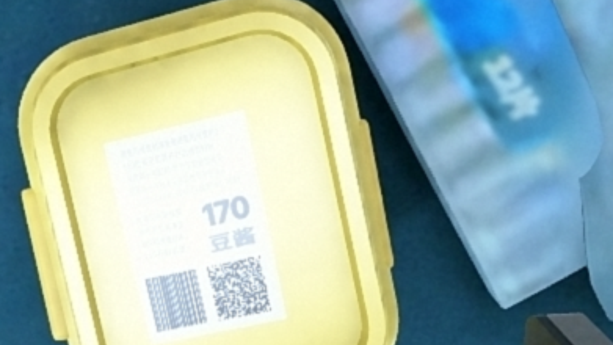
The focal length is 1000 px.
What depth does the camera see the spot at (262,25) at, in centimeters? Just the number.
21.5
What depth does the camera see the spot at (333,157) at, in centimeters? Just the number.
22.3
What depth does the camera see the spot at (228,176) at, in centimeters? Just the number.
22.3
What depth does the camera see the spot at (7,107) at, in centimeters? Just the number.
27.0
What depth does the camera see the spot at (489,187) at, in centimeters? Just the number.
27.3
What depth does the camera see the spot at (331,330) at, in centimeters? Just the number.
23.4
